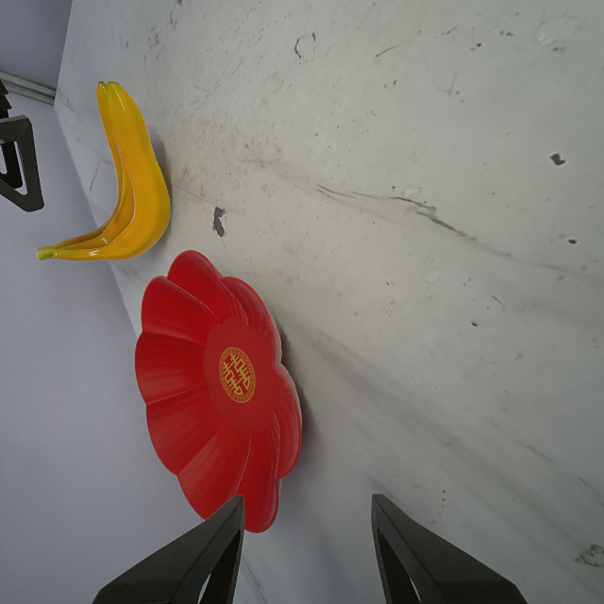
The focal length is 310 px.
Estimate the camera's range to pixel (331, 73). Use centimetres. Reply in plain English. That's 22.5 centimetres.
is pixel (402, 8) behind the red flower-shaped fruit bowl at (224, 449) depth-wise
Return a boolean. false
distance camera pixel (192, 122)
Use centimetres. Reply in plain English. 33.9 centimetres, roughly.
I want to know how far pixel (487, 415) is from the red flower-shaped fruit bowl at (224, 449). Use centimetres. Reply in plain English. That's roughly 26.4 centimetres.
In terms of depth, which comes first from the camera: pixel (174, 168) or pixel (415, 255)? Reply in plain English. Pixel (415, 255), by the look of it.
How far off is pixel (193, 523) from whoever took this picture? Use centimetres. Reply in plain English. 42.0 centimetres from the camera.
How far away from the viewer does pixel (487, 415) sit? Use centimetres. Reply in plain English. The camera is 18.0 centimetres from pixel (487, 415).
